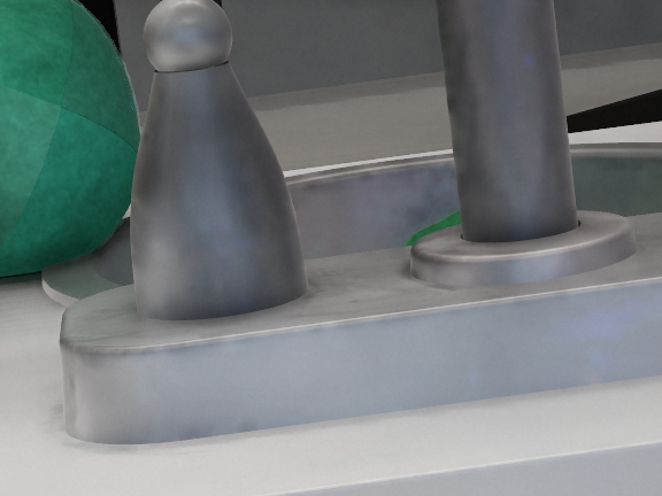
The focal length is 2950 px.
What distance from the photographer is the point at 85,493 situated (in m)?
0.445

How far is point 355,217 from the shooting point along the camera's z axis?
2.266ft

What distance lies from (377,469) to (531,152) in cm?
7.3

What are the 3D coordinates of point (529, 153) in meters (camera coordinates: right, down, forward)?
(0.033, -0.016, 0.485)

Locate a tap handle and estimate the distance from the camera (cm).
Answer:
(191, 229), 48.0 cm

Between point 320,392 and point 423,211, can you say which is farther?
point 423,211

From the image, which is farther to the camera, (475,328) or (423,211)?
(423,211)

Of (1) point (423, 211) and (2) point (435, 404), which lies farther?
(1) point (423, 211)

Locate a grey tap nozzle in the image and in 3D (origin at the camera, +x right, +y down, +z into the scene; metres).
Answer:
[492,60], at (0.026, -0.031, 0.482)

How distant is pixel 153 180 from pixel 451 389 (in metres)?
0.060

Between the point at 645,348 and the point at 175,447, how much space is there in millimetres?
77

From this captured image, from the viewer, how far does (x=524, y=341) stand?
47.0 cm

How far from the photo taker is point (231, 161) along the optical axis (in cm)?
48.1

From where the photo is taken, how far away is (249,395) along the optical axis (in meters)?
0.469

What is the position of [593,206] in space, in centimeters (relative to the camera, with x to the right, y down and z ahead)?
(6.1, -1.0, 68.1)

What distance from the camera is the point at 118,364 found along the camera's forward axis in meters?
0.469

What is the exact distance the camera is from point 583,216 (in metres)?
0.502

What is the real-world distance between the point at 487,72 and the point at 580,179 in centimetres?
20.3

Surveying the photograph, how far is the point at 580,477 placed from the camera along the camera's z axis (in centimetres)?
43.3
